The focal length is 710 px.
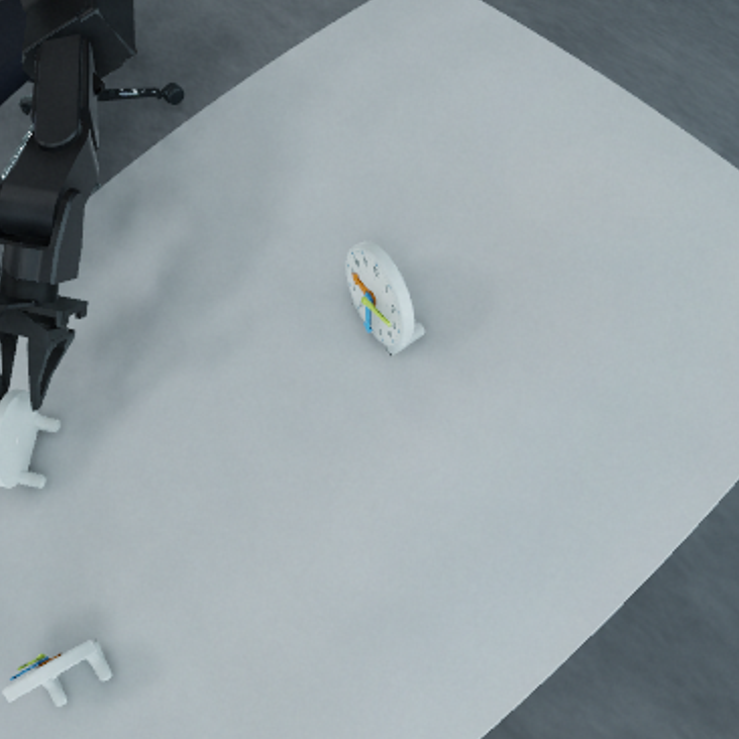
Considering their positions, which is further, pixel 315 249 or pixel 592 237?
pixel 315 249

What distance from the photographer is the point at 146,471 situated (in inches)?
24.68

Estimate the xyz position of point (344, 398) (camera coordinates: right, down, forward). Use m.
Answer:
(-0.022, 0.025, 0.614)

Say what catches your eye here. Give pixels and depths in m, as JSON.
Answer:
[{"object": "white teaching clock", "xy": [15, 418], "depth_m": 0.610}]

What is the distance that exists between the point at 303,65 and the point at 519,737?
1.108 m

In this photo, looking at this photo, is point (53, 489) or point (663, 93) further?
point (663, 93)

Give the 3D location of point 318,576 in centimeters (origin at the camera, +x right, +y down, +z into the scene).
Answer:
(-4.5, 16.6, 55.7)

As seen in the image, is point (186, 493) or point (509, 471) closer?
point (509, 471)

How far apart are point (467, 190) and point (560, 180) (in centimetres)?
9.2

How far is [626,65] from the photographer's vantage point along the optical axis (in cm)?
165.6

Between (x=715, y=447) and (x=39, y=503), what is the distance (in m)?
0.619

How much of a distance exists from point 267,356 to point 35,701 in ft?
1.293

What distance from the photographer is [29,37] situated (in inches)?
24.43

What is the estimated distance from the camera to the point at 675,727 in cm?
105.2

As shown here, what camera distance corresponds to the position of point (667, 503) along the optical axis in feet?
1.701

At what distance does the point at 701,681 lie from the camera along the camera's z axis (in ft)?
3.520

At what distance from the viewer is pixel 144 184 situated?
0.772 metres

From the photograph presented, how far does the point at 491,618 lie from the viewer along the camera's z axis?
0.515 meters
